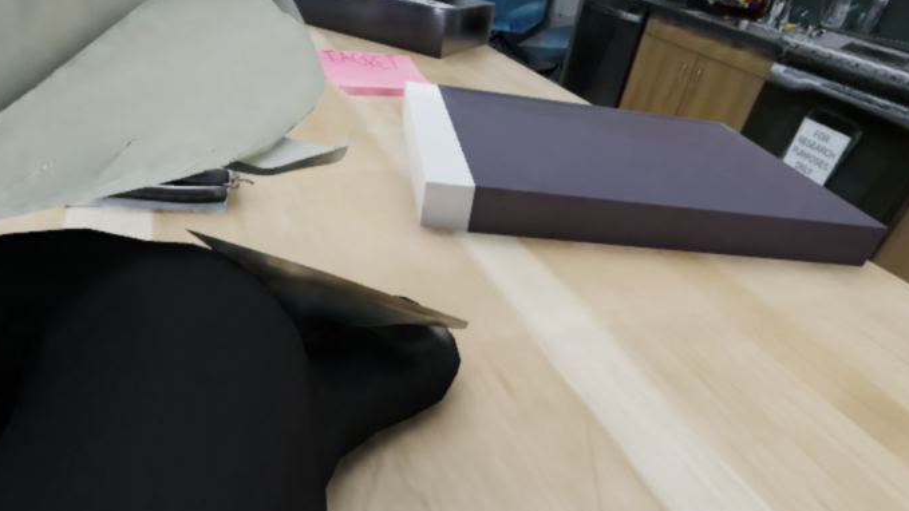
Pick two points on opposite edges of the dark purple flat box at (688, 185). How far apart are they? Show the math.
Actual size ≈ 21.2 cm
Edge pixels: (408, 153), (852, 205)
Apparent size = sqrt((852 - 408)^2 + (205 - 153)^2) = 447 px
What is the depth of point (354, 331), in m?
0.134
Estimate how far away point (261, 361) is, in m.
0.086
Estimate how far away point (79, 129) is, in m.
0.083
